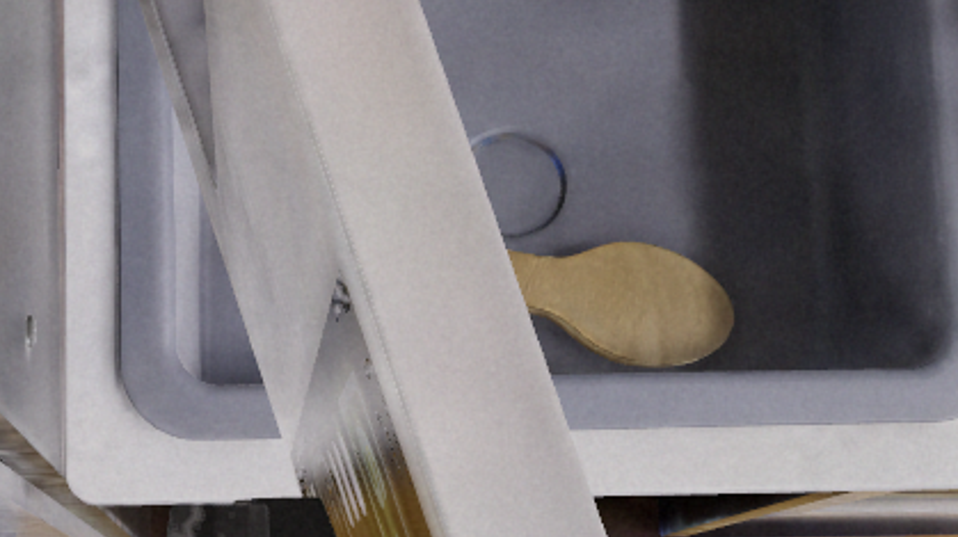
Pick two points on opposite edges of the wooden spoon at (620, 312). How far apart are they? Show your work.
Actual size ≈ 4.0 cm
Endpoints: (620, 242), (620, 362)
Apparent size = 362 − 242 = 120 px
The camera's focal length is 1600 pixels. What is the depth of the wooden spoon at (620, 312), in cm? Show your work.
Depth = focal length × actual size ÷ apparent size = 1600 × 4.0 ÷ 120 = 53.3 cm
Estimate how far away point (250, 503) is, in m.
0.112
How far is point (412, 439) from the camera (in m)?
0.100
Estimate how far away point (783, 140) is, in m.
0.542
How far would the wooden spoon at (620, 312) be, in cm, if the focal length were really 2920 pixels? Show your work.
Depth = focal length × actual size ÷ apparent size = 2920 × 4.0 ÷ 120 = 97.3 cm
